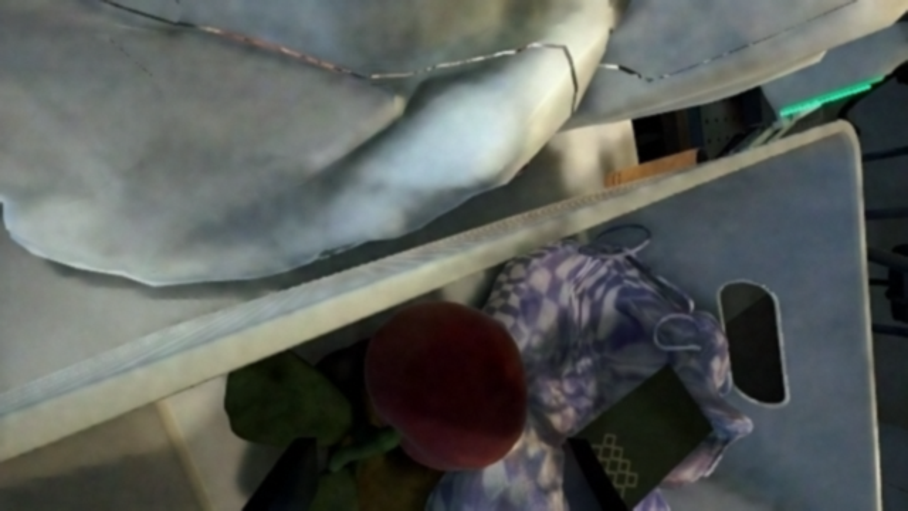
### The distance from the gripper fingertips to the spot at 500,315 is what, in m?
Something like 0.114 meters.

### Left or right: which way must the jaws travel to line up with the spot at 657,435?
Right, as far as I can tell.

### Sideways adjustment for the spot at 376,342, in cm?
Should be 3.0 centimeters left.

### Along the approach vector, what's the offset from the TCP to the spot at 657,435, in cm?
Approx. 4.6 centimeters.

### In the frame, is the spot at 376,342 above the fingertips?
Yes.

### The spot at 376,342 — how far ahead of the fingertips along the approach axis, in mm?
19 millimeters in the pointing direction.

